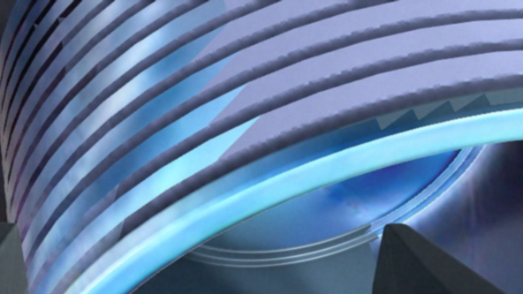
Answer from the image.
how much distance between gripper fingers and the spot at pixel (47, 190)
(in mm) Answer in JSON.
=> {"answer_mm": 399}
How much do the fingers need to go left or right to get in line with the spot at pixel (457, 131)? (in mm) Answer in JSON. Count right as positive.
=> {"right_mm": 125}
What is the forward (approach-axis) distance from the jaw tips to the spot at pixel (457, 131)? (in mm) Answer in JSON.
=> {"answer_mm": 228}
